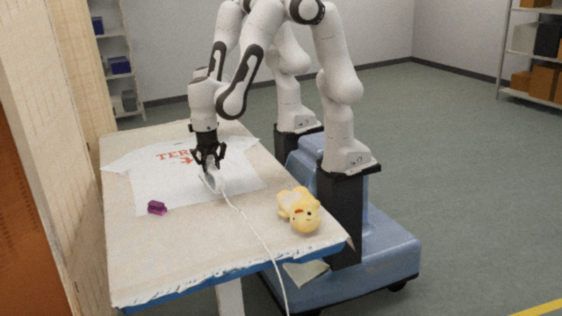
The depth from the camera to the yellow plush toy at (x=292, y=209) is 143 cm.
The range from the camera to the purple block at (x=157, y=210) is 155 cm.
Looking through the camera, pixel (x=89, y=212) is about 192 cm away.
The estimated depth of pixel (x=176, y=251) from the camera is 136 cm.
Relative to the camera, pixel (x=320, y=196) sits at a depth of 186 cm.
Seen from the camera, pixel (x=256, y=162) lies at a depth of 191 cm.
